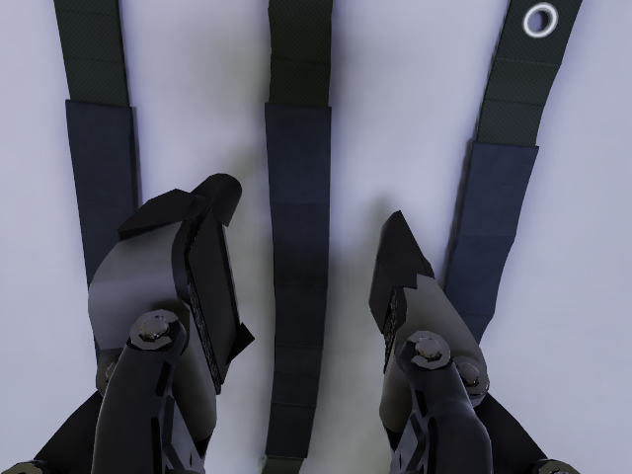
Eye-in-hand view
Prompt: How far are the pincers' tips from pixel 199,68?
a: 1.2 inches
b: 2.5 inches
Response: b

Prompt: Tell the distance of the fingers tips to pixel 368,269.
a: 3.9 inches
b: 8.0 inches
c: 1.9 inches
Response: c

Prompt: Could you estimate how far pixel 322,166 is from the camera?
a: 5.5 inches
b: 2.9 inches
c: 10.6 inches
Response: a

